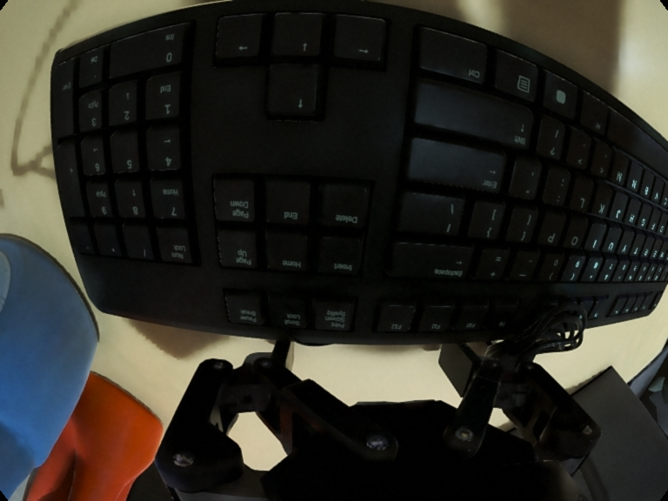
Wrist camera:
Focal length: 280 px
### Depth reading at the black keyboard at [482, 232], in mm?
101 millimeters.

### How long would a straight line from the black keyboard at [482, 232] to point [98, 88] be, in mm?
170 millimeters.

### Find the depth of point [113, 214]. Report lengths in mm.
94 millimeters.

### the camera and point [98, 88] less than 30 millimeters apart? (yes/no)
No.

